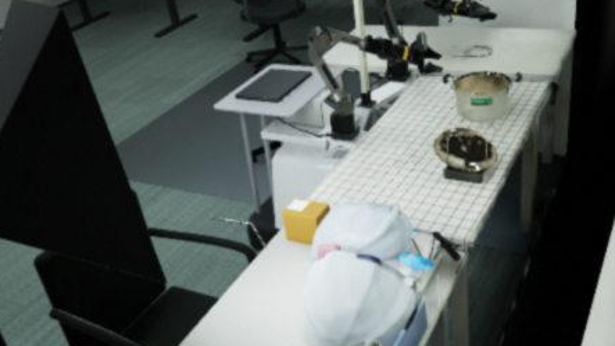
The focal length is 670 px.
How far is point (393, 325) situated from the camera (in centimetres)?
157.8

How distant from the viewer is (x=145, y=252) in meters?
1.472

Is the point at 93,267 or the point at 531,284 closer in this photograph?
the point at 93,267

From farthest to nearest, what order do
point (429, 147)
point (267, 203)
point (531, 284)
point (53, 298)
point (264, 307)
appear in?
point (267, 203) → point (531, 284) → point (429, 147) → point (53, 298) → point (264, 307)

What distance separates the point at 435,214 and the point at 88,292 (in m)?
1.149

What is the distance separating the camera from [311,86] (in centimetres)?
305.0

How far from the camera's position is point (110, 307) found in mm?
2272

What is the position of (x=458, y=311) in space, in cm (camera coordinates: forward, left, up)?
(223.1, -50.7, -46.5)

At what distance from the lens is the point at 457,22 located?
3.711 m

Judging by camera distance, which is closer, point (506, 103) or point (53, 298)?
point (53, 298)

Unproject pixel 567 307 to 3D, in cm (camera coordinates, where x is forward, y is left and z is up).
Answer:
(274.6, -107.1, -55.6)

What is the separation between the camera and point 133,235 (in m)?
1.444

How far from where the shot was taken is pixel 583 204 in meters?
3.352

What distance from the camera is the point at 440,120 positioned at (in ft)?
8.908

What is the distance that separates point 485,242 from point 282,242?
141.9cm

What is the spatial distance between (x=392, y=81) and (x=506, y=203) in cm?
92.8

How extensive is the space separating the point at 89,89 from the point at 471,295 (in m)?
2.081
